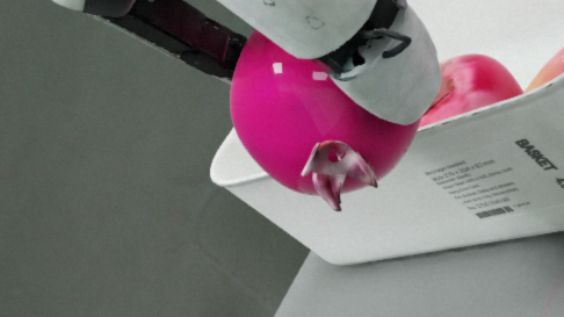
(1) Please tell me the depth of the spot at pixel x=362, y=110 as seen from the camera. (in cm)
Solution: 39.2 cm
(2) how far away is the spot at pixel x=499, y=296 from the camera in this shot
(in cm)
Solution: 51.6 cm
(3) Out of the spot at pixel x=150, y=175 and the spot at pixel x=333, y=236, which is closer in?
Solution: the spot at pixel x=333, y=236
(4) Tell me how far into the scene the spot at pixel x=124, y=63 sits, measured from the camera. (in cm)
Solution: 84.2 cm
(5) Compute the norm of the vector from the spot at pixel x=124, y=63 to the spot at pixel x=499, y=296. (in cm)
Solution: 42.2 cm
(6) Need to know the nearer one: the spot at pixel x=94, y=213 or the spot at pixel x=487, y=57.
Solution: the spot at pixel x=487, y=57
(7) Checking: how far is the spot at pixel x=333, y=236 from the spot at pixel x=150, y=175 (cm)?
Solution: 27.3 cm
